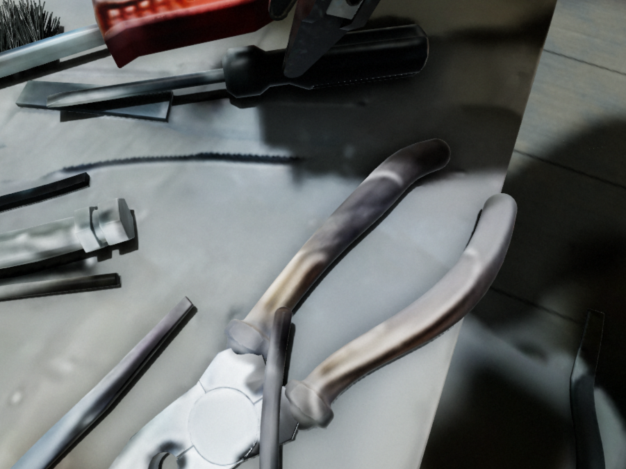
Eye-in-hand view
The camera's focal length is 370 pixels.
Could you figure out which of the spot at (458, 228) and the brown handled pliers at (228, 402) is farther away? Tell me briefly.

Looks like the spot at (458, 228).

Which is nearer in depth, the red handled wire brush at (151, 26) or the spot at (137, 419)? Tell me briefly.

The spot at (137, 419) is nearer the lens.

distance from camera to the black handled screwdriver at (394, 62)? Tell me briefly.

Estimated at 169 mm.

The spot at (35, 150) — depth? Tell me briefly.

It's 152 mm away.

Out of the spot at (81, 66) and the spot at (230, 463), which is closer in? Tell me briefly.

The spot at (230, 463) is closer to the camera.

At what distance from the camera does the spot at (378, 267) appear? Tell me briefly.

The depth is 149 mm.

